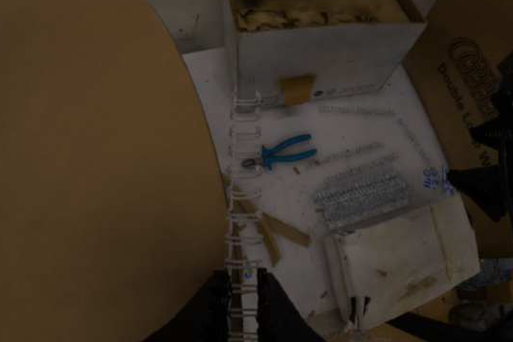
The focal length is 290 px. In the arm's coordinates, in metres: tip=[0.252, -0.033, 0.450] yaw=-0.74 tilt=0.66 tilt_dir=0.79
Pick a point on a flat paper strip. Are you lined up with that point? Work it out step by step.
Flat paper strip: pixel (276, 225)
Where the gripper would land if lowered vertically: (245, 254)
Offset right in the picture ≈ 0.055 m
Offset up in the picture ≈ 0.053 m
Picture right, in the arm's axes = (cos(yaw), sin(yaw)) = (cos(-0.74), sin(-0.74)) = (0.738, -0.674)
Picture up, in the arm's axes = (-sin(yaw), cos(yaw)) = (0.674, 0.738)
Move = offset right × picture right + offset up × picture up = 0.055 × (0.738, -0.674) + 0.053 × (0.674, 0.738) = (0.076, 0.002) m
Target = tip + move = (0.252, -0.033) + (0.076, 0.002) = (0.328, -0.031) m
Length of the move = √(0.076² + 0.002²) = 0.076 m
Lined up (within 0.02 m)? 0.076 ≥ 0.02, so no
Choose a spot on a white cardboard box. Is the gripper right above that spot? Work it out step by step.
White cardboard box: pixel (330, 43)
Where the gripper would land if lowered vertically: (245, 254)
Offset right in the picture ≈ 0.126 m
Offset up in the picture ≈ 0.301 m
Picture right, in the arm's axes = (cos(yaw), sin(yaw)) = (cos(-0.74), sin(-0.74)) = (0.738, -0.674)
Picture up, in the arm's axes = (-sin(yaw), cos(yaw)) = (0.674, 0.738)
Move = offset right × picture right + offset up × picture up = 0.126 × (0.738, -0.674) + 0.301 × (0.674, 0.738) = (0.296, 0.137) m
Target = tip + move = (0.252, -0.033) + (0.296, 0.137) = (0.548, 0.104) m
Length of the move = √(0.296² + 0.137²) = 0.326 m
Lined up (within 0.02 m)? 0.326 ≥ 0.02, so no
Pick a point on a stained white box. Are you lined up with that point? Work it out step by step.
Stained white box: pixel (385, 288)
Where the gripper would land if lowered vertically: (245, 254)
Offset right in the picture ≈ 0.210 m
Offset up in the picture ≈ -0.061 m
Picture right, in the arm's axes = (cos(yaw), sin(yaw)) = (cos(-0.74), sin(-0.74)) = (0.738, -0.674)
Picture up, in the arm's axes = (-sin(yaw), cos(yaw)) = (0.674, 0.738)
Move = offset right × picture right + offset up × picture up = 0.210 × (0.738, -0.674) + (-0.061) × (0.674, 0.738) = (0.114, -0.187) m
Target = tip + move = (0.252, -0.033) + (0.114, -0.187) = (0.366, -0.220) m
Length of the move = √(0.114² + (-0.187)²) = 0.219 m
Lined up (within 0.02 m)? 0.219 ≥ 0.02, so no
